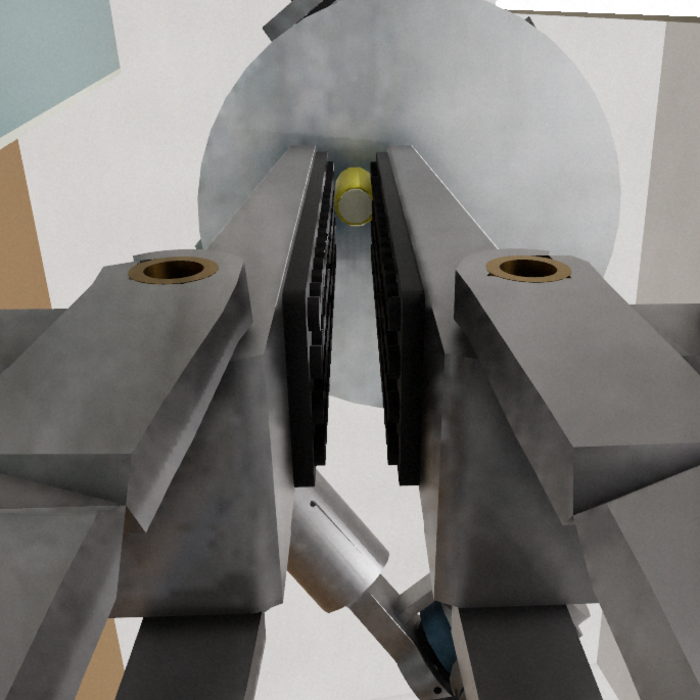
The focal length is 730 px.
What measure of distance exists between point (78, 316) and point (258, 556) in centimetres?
2.3

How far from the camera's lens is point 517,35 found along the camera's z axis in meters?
0.124

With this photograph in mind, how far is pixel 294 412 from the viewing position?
0.222ft

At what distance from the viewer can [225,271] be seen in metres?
0.051

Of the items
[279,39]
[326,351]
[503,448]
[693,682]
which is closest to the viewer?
[693,682]

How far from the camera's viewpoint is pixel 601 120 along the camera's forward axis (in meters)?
0.129

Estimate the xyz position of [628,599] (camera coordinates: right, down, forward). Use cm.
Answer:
(0.9, 0.8, 2.4)

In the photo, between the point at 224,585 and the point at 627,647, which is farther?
the point at 224,585

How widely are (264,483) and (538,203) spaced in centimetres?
9.9

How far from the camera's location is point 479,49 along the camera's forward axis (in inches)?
4.91

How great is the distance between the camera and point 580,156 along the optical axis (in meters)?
0.132

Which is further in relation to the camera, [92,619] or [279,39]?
[279,39]

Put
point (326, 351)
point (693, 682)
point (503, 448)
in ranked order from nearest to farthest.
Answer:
1. point (693, 682)
2. point (503, 448)
3. point (326, 351)

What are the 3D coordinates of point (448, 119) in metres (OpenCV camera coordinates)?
(0.017, -0.040, 0.130)

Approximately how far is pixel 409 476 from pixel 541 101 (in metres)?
0.085

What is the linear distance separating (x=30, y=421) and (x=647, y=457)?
0.026 metres

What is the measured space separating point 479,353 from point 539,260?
1.1 cm

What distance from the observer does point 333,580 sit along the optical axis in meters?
0.580

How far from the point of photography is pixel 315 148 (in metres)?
0.127

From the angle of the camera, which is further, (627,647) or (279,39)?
(279,39)

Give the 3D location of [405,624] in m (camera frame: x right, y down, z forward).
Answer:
(0.047, 0.231, 0.605)

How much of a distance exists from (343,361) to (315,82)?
0.053 meters

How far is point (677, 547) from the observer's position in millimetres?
24
